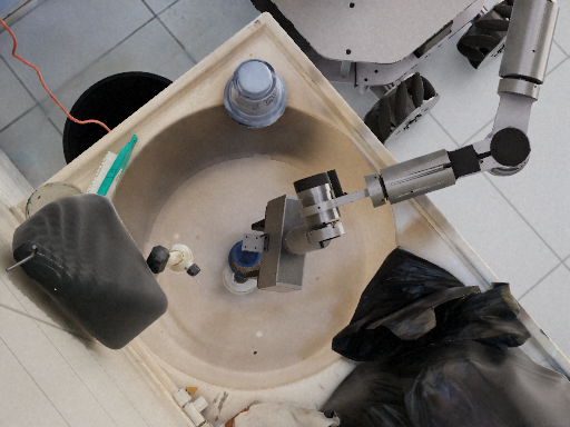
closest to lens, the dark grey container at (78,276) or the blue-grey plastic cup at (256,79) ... the dark grey container
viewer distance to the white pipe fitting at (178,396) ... 1.74 m
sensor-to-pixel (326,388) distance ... 1.77 m
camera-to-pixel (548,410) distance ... 1.65 m
